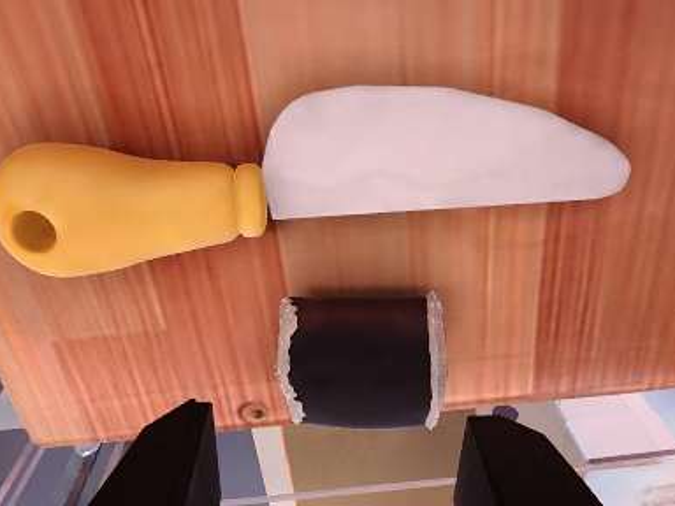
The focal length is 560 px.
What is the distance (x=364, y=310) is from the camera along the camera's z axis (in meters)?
0.115

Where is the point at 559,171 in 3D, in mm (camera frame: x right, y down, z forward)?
(46, -17, 117)

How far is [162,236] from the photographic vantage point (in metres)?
0.108

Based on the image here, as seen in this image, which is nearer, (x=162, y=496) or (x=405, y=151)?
(x=162, y=496)

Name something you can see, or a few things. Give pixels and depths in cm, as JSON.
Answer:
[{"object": "toy knife", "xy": [435, 155], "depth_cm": 11.2}]

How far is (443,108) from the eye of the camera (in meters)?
0.108

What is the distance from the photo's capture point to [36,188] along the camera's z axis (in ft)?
0.329

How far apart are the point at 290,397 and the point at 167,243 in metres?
0.041

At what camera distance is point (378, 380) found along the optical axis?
0.112m

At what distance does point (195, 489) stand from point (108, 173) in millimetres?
59

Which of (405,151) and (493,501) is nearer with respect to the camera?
(493,501)

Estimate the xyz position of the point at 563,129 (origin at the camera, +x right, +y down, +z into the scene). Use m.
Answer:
(0.045, -0.025, 0.113)

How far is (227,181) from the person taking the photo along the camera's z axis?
107 mm

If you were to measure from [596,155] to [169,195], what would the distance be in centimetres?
8.6

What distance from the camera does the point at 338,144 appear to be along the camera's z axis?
0.109 metres

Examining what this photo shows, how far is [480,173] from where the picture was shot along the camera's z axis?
0.377 feet

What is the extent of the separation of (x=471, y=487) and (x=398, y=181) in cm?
5.8
